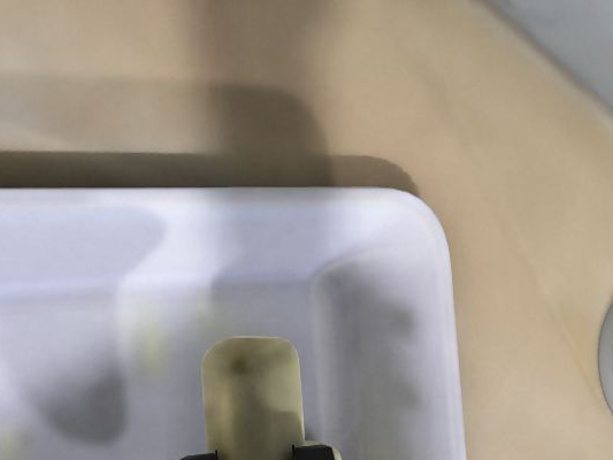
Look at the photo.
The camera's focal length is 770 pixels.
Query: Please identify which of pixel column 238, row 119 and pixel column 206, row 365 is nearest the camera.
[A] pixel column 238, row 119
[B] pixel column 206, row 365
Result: B
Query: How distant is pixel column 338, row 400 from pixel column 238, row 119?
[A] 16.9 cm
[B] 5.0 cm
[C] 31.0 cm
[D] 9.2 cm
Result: D
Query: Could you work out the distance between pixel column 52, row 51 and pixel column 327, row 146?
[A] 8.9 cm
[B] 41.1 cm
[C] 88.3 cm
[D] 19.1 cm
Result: A
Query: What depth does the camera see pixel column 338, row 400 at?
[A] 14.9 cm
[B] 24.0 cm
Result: B
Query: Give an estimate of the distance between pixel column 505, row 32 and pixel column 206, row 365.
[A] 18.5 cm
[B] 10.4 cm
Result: A
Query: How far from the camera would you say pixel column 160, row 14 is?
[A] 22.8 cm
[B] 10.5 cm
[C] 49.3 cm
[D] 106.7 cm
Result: A
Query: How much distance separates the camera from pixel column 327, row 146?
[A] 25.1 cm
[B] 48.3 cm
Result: A
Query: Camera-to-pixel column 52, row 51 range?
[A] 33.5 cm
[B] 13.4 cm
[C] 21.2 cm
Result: C
